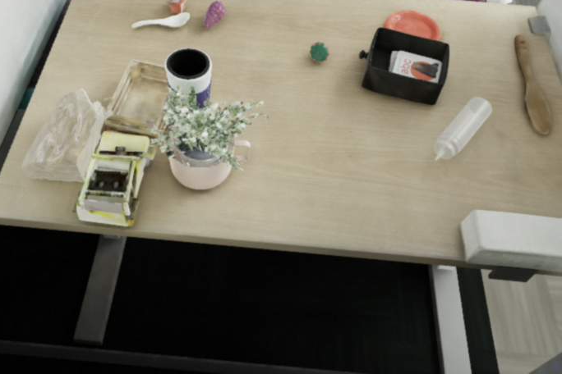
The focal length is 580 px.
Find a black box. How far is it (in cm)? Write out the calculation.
Position in the image: (378, 55)
Edge pixels: (359, 55), (446, 76)
Size in pixels = √((446 − 359)² + (76 − 55)²) = 89 px
Physical size ≈ 19.3 cm
Depth = focal length × physical size / size in pixels = 580 × 19.3 / 89 = 125.8 cm
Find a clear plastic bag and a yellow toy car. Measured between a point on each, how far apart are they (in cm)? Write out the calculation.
Clear plastic bag: pixel (78, 122), depth ≈ 107.9 cm
Yellow toy car: pixel (108, 180), depth ≈ 99.5 cm
Gap across the image ≈ 12.7 cm
Depth gap = 107.9 − 99.5 = 8.4 cm
Total distance = √(gap across the image² + depth gap²) = √(12.7² + 8.4²) = 15.2 cm
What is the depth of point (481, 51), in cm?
137.5
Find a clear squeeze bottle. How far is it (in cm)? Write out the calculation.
Position in the image: (460, 122)
Edge pixels: (455, 117), (474, 133)
Size in pixels = √((474 − 455)² + (133 − 117)²) = 25 px
Physical size ≈ 4.9 cm
Depth = focal length × physical size / size in pixels = 580 × 4.9 / 25 = 113.7 cm
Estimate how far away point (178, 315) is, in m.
1.723
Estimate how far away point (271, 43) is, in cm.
136.4
